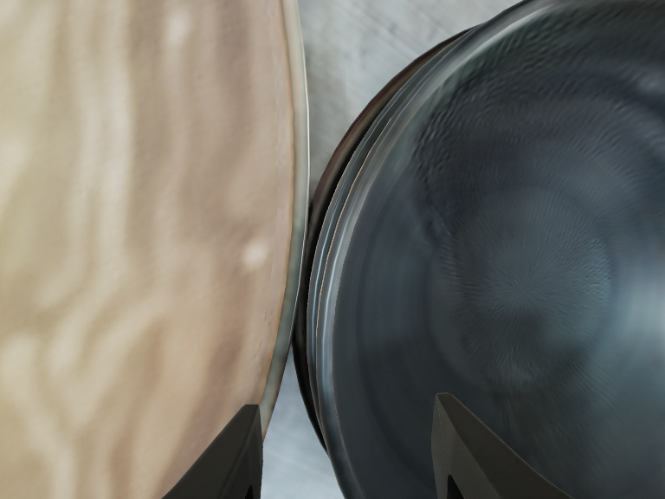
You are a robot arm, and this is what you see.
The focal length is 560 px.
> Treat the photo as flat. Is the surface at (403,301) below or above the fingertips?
above
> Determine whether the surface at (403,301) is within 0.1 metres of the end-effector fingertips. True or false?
true
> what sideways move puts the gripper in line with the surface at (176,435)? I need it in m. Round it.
0.04 to the left
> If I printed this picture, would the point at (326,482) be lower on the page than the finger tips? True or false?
true
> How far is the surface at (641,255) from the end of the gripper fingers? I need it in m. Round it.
0.15
